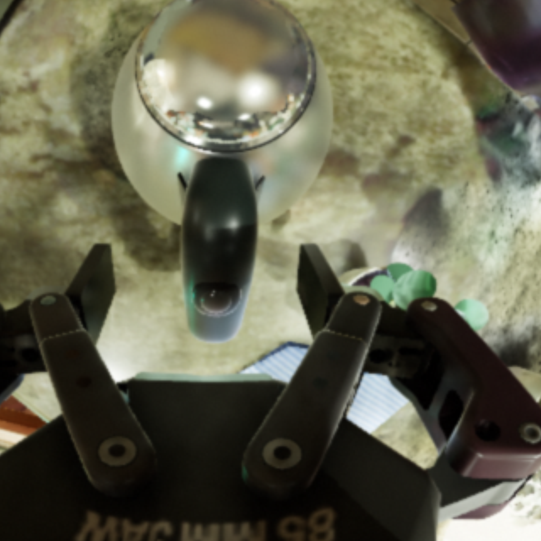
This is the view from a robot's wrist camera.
> How far is the silver kettle near x=252, y=149 from where the picture was taken? (Unit: mm)
163 mm
> Camera-wise, the point at x=65, y=401 or the point at x=366, y=98, which is closer?
the point at x=65, y=401
> For the point at x=452, y=514 and the point at x=180, y=371, whose distance to the camera is larger?
the point at x=180, y=371
> Distance between the point at x=366, y=98 and the silver kettle near x=252, y=149 please
(Unit: mm)
277 mm
> Work out how far the point at x=437, y=261 is from the camera's viewpoint. (Unit: mm)
417 mm
> If I'm looking through this camera, how far away is the point at x=19, y=381? (Unit: mm)
98 mm
> distance from the point at x=180, y=371 to the point at x=452, y=514? (Unit: mm)
352 mm
> How far is the point at x=247, y=415 from where the picture was taken? (Unit: mm)
75 mm
